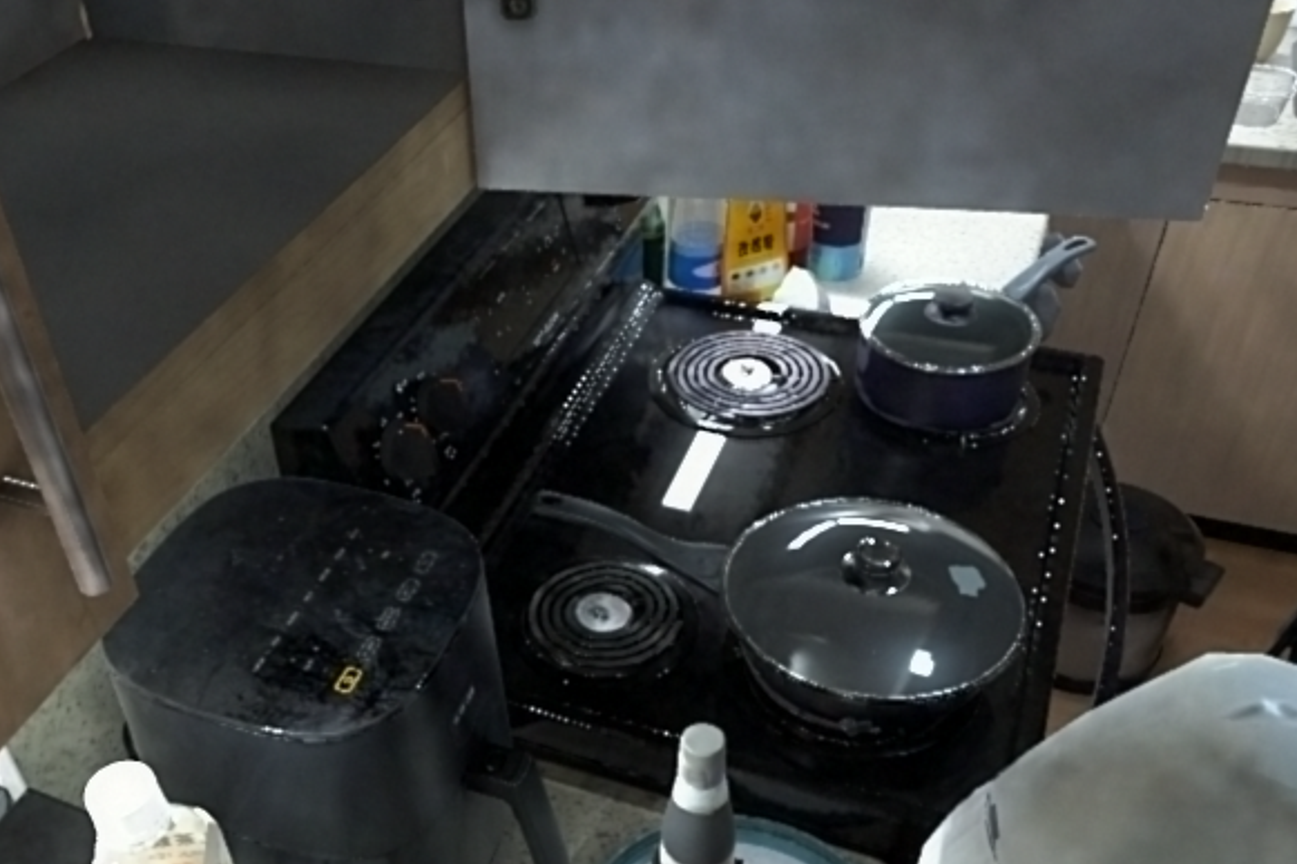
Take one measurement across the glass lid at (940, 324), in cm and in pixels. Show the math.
Physical span ≈ 18.7 cm
Opposite edges: (862, 324), (1037, 324)
Apparent span = 1037 − 862 = 175 px
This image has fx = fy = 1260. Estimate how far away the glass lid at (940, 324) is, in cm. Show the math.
Depth = focal length × physical span / apparent span = 1260 × 18.7 / 175 = 134.6 cm
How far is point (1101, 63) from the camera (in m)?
0.635
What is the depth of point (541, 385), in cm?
141.7
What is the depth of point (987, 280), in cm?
175.0
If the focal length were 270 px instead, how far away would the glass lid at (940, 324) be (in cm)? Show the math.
Depth = focal length × physical span / apparent span = 270 × 18.7 / 175 = 28.9 cm
